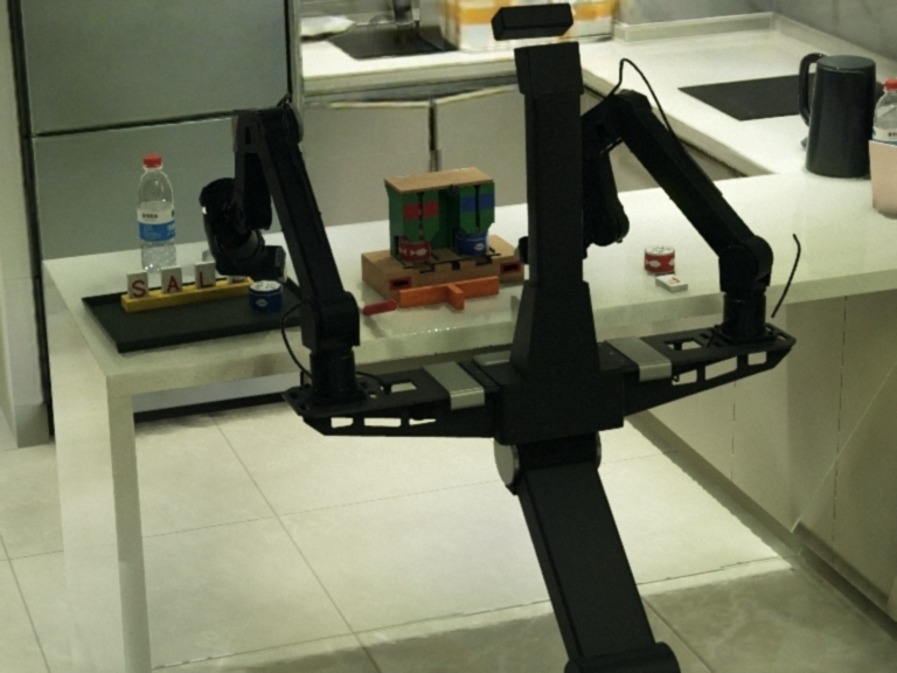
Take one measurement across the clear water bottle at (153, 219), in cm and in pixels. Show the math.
Real size ≈ 6.4 cm
Endpoints: (138, 220), (175, 218)
Size in the image = sqrt((175 - 138)^2 + (220 - 218)^2) = 37 px
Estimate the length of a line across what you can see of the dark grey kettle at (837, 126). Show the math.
Real size ≈ 24.8 cm
Endpoints: (837, 55), (837, 178)
Size in the image = 178 - 55 = 123 px
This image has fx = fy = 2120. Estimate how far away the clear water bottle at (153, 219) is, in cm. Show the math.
Depth = focal length * real size / size in the image = 2120 * 6.4 / 37 = 366.7 cm
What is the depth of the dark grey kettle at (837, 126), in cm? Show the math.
Depth = focal length * real size / size in the image = 2120 * 24.8 / 123 = 427.4 cm
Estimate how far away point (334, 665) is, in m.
4.144
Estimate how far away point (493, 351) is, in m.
5.613
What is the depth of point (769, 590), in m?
4.410
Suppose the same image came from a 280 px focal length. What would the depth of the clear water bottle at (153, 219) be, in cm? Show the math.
Depth = focal length * real size / size in the image = 280 * 6.4 / 37 = 48.4 cm
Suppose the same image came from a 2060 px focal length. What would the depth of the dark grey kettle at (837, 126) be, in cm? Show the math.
Depth = focal length * real size / size in the image = 2060 * 24.8 / 123 = 415.3 cm
